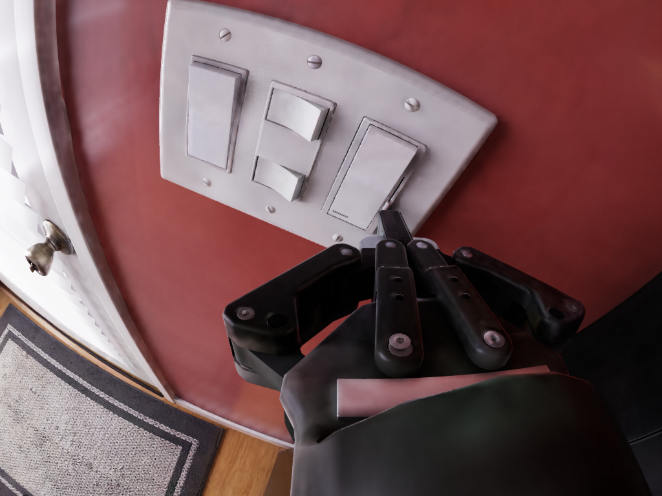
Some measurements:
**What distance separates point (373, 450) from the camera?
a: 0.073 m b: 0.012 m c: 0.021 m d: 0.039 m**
d

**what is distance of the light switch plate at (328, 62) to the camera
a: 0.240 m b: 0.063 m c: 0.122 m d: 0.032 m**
c

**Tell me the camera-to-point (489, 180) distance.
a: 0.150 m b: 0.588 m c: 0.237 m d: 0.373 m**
a

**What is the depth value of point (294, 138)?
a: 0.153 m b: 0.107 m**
a

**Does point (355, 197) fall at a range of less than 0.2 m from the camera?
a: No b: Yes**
b

